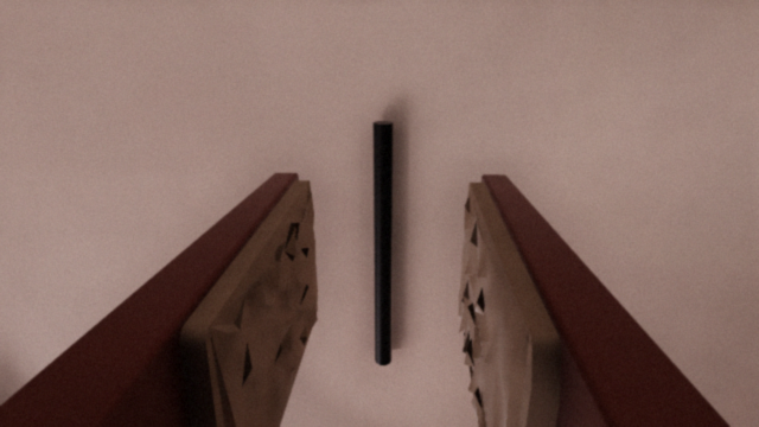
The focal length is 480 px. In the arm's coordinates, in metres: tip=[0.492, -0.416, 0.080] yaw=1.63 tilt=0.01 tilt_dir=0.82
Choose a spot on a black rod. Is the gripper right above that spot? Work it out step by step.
Black rod: pixel (386, 237)
Where the gripper would land: (394, 189)
Offset right in the image ≈ -0.002 m
Offset up in the image ≈ -0.009 m
Image right, in the arm's axes = (cos(yaw), sin(yaw)) = (cos(1.63), sin(1.63)) = (-0.059, 0.998)
Image up, in the arm's axes = (-sin(yaw), cos(yaw)) = (-0.998, -0.059)
Move = offset right × image right + offset up × image up = -0.002 × (-0.059, 0.998) + (-0.009) × (-0.998, -0.059) = (0.009, -0.001) m
Target = tip + move = (0.492, -0.416) + (0.009, -0.001) = (0.501, -0.417) m
Distance to move = √(0.009² + (-0.001)²) = 0.009 m
Lined up (within 0.02 m)? 0.009 < 0.02, so yes
